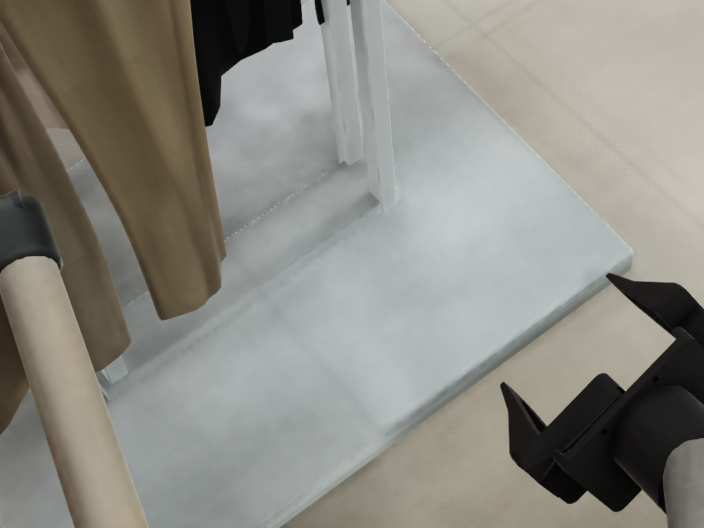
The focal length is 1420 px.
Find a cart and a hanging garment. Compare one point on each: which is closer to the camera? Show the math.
Cart: at (104, 480), depth ≈ 57.0 cm
Hanging garment: at (275, 26), depth ≈ 158.6 cm
Compare the depths: 57.0 < 158.6
Closer to the camera: cart
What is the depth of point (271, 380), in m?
1.677
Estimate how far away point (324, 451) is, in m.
1.624
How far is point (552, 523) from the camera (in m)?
1.605
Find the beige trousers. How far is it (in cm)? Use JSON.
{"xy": [78, 15], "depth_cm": 107.0}
